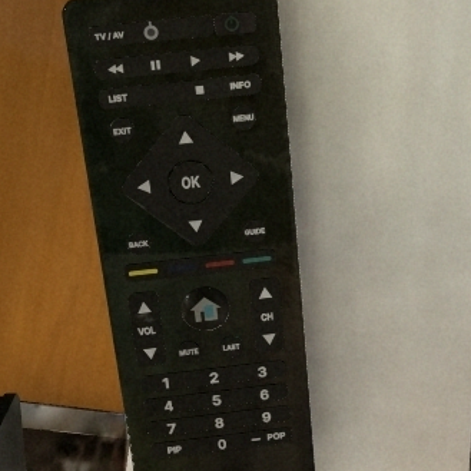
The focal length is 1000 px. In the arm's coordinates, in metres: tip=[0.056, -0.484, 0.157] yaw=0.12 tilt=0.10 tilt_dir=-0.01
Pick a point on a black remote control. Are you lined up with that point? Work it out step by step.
Black remote control: at (171, 245)
Where the gripper would land: (226, 254)
Offset right in the picture ~ -0.016 m
Offset up in the picture ~ 0.003 m
Picture right, in the arm's axes = (cos(yaw), sin(yaw)) = (cos(0.12), sin(0.12)) = (0.993, 0.120)
Picture up, in the arm's axes = (-sin(yaw), cos(yaw)) = (-0.120, 0.993)
Move = offset right * picture right + offset up * picture up = -0.016 * (0.993, 0.120) + 0.003 * (-0.120, 0.993) = (-0.016, 0.001) m
New position = tip + move = (0.056, -0.484) + (-0.016, 0.001) = (0.040, -0.483) m
Length of the move = sqrt((-0.016)**2 + 0.001**2) = 0.016 m
Lined up (within 0.02 m)? 0.016 < 0.02, so yes
